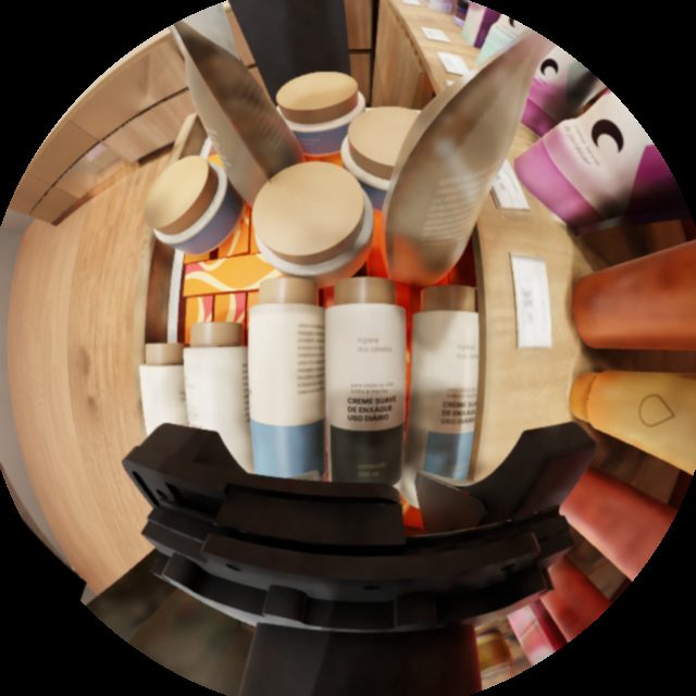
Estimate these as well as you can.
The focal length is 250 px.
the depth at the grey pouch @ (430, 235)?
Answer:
4.4 in
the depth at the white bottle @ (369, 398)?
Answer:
6.0 in
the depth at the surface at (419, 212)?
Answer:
3.4 in
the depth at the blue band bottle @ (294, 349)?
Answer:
6.2 in
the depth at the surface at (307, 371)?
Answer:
6.4 in
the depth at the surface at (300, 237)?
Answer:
5.7 in
